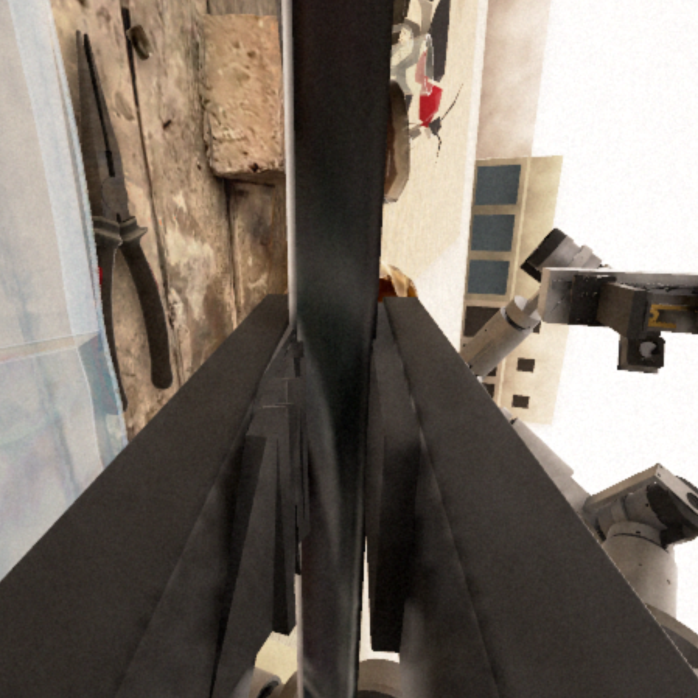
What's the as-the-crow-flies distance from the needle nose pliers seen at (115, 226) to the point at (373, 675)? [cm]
43.6 cm.

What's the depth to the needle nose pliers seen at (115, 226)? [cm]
23.0 cm.

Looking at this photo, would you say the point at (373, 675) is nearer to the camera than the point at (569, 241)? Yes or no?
Yes.

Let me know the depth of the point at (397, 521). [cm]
3.8 cm.

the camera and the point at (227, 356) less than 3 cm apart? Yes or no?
No.

